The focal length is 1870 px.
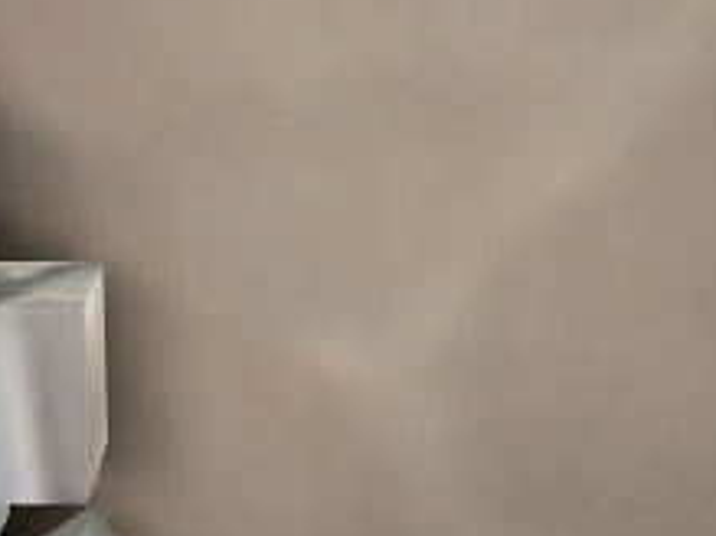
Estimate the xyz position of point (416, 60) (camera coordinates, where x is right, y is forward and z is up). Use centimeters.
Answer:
(0.5, 16.2, 1.8)

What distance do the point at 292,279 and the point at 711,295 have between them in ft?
0.121

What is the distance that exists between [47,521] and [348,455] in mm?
28

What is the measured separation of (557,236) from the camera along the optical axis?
0.166m

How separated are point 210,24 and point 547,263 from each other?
0.036 meters

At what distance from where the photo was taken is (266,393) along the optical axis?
0.553 feet

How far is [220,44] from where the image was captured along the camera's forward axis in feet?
0.528

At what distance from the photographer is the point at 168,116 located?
16.2 cm

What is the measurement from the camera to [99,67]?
0.161 m

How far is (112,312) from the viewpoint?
166 mm

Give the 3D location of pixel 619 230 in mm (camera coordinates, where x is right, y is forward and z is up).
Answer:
(23, 166, 3)

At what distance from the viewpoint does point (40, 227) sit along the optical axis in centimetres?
16.4

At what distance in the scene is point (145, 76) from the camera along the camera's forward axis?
0.530ft

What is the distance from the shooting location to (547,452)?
17.0 centimetres

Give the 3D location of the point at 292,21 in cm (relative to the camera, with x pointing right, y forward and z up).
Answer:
(-0.6, 16.1, 2.1)
